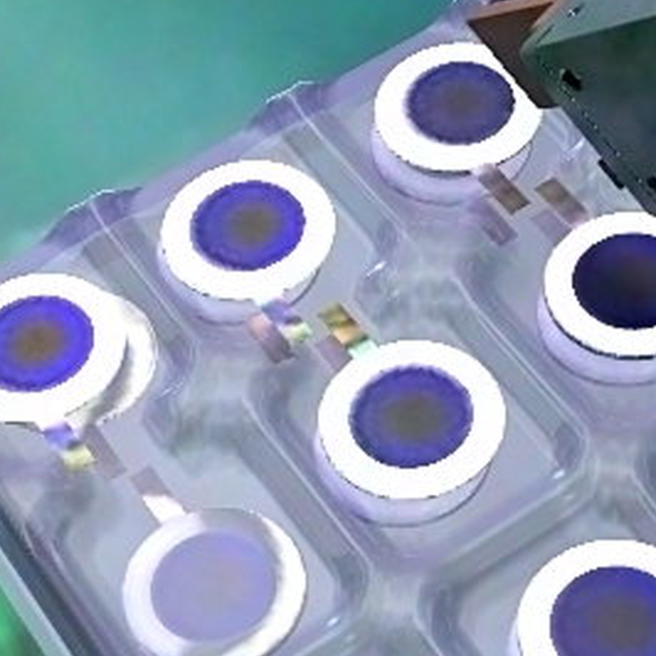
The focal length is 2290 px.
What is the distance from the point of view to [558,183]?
0.56 metres

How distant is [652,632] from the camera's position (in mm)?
485

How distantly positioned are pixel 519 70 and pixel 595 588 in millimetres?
115

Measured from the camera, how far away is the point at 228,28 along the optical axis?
64.5cm

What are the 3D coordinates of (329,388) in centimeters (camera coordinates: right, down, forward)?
(0.0, 1.4, 53.0)

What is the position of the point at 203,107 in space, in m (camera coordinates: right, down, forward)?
(-0.034, -0.061, 0.629)

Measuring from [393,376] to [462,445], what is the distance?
0.082ft

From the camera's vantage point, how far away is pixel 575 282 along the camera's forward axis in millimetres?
540

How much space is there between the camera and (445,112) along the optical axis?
575 millimetres

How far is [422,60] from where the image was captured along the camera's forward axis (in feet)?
1.92

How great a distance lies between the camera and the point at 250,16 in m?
0.65

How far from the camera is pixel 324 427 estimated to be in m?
0.52

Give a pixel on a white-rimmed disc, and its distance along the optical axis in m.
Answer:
[385, 398], 0.526 m
